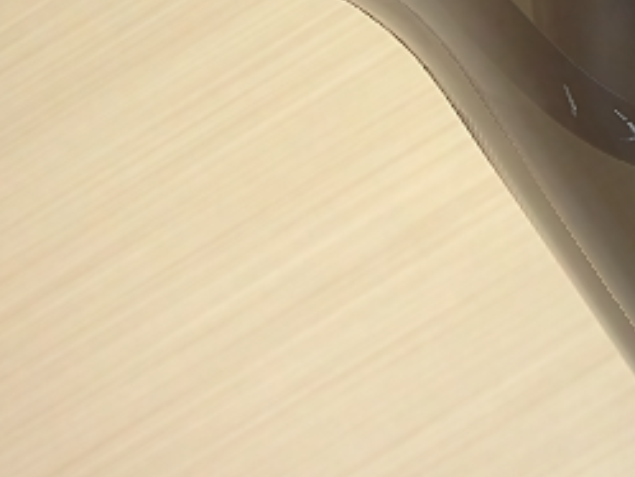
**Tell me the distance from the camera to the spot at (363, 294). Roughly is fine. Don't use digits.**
thirty-five centimetres

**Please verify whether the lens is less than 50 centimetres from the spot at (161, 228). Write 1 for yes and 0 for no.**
1

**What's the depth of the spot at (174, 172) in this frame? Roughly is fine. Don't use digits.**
thirty-nine centimetres

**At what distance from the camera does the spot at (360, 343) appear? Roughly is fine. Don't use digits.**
thirty-five centimetres

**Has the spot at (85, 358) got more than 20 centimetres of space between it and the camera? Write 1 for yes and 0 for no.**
1

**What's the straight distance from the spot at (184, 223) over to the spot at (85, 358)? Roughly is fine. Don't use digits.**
two centimetres

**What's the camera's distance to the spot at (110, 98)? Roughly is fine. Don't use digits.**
forty-one centimetres

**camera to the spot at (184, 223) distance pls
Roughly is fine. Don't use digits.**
thirty-eight centimetres

